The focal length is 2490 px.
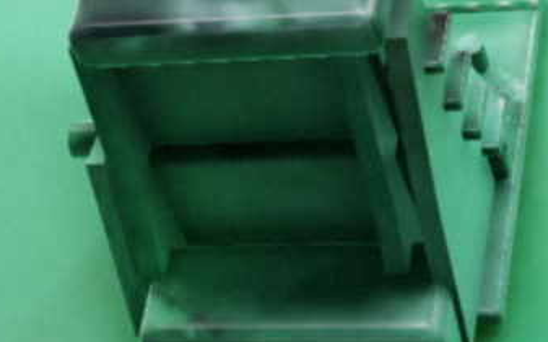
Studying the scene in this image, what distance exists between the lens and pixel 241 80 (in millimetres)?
318

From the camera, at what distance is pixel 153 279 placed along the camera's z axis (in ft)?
1.10

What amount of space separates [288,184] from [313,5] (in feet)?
0.11

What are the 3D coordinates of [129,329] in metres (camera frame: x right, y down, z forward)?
(-0.020, 0.022, 0.352)

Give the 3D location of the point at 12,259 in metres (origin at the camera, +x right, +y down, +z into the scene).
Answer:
(-0.039, 0.013, 0.366)

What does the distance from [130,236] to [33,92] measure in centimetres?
5.5

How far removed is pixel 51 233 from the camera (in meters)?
0.37

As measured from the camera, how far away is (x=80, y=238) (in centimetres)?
36.5

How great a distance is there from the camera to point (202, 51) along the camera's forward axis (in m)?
0.31

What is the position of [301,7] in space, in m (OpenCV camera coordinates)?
(0.003, -0.020, 0.303)

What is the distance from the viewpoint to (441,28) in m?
0.31

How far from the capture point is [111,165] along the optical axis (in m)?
0.33

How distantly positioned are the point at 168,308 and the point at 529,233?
52 millimetres

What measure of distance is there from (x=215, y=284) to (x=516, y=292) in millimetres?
41

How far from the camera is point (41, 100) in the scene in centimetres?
38.4

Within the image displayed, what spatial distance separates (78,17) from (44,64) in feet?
0.25

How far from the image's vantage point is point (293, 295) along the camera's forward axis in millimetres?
328

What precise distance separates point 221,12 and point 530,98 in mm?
66
